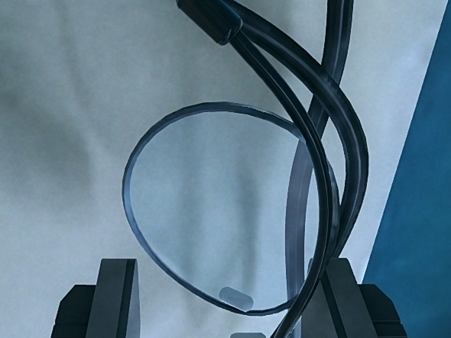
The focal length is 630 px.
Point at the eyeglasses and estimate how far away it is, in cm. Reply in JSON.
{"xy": [248, 172], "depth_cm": 9.9}
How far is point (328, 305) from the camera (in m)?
0.110
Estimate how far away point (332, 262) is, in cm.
12.1
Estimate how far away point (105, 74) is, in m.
0.120
